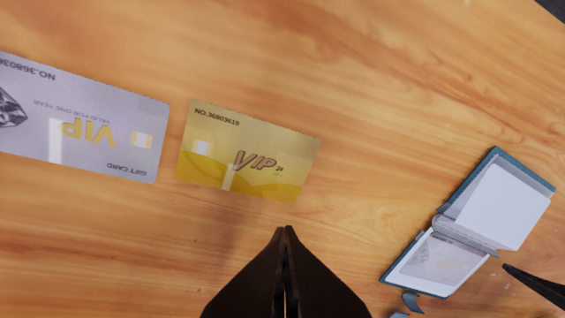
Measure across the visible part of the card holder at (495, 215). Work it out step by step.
Real size ≈ 15.7 cm
Edges: (424, 294), (527, 167)
Size in the image = sqrt((527 - 424)^2 + (294 - 167)^2) = 164 px
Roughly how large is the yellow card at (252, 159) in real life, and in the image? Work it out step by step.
Real size ≈ 8.6 cm
Edges: (182, 138), (307, 176)
Size in the image = sqrt((307 - 182)^2 + (176 - 138)^2) = 131 px
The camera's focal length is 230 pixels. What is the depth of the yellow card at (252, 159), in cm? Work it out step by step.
Depth = focal length * real size / size in the image = 230 * 8.6 / 131 = 15.1 cm
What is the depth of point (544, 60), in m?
0.160
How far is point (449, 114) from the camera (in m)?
0.165
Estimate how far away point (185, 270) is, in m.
0.181
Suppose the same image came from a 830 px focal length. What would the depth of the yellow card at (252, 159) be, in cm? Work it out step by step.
Depth = focal length * real size / size in the image = 830 * 8.6 / 131 = 54.5 cm
